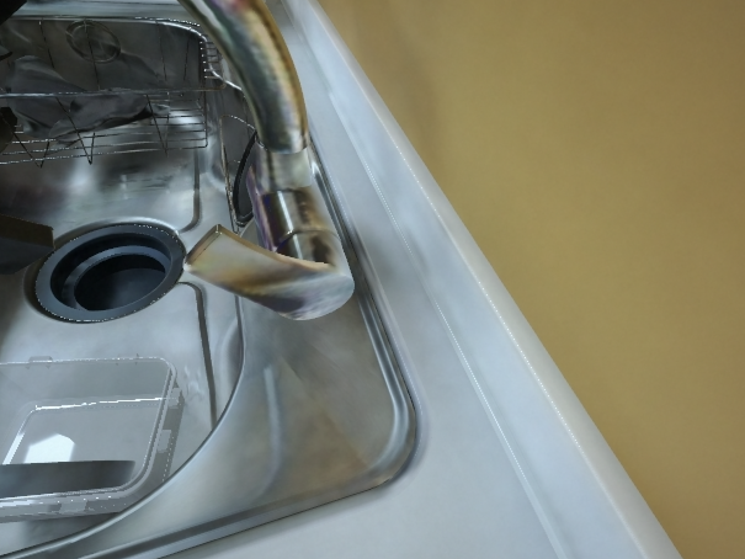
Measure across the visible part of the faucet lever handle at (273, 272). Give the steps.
True size ~ 8.8 cm
Opposite edges: (183, 267), (351, 277)
Apparent size = sqrt((351 - 183)**2 + (277 - 267)**2) = 168 px
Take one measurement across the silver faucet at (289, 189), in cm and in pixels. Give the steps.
True size ~ 5.0 cm
Opposite edges: (250, 198), (316, 184)
Apparent size = sqrt((316 - 250)**2 + (198 - 184)**2) = 67 px
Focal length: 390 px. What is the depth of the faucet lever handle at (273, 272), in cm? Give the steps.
Depth = focal length * true size / apparent size = 390 * 8.8 / 168 = 20.4 cm
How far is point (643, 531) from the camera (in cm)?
16.8
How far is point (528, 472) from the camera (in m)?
0.232
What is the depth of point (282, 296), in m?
0.205
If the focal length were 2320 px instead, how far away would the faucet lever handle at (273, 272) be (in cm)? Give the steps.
Depth = focal length * true size / apparent size = 2320 * 8.8 / 168 = 121.5 cm
